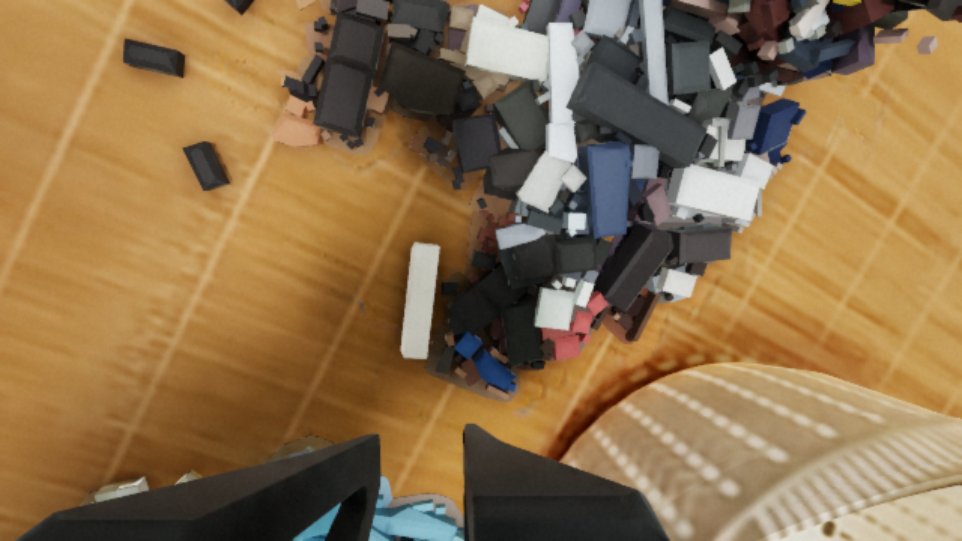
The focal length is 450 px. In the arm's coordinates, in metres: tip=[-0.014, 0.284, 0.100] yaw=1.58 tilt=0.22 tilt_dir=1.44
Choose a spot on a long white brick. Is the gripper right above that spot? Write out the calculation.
Long white brick: pixel (420, 275)
Spot straight below the gripper: (406, 354)
Offset right in the picture ≈ 0.006 m
Offset up in the picture ≈ 0.034 m
Picture right, in the arm's axes = (cos(yaw), sin(yaw)) = (cos(1.58), sin(1.58)) = (-0.009, 1.000)
Picture up, in the arm's axes = (-sin(yaw), cos(yaw)) = (-1.000, -0.009)
Move = offset right × picture right + offset up × picture up = 0.006 × (-0.009, 1.000) + 0.034 × (-1.000, -0.009) = (-0.034, 0.006) m
Goal = tip + move = (-0.014, 0.284) + (-0.034, 0.006) = (-0.048, 0.290) m
Length of the move = √((-0.034)² + 0.006²) = 0.035 m
Lined up (within 0.02 m)? 0.035 ≥ 0.02, so no
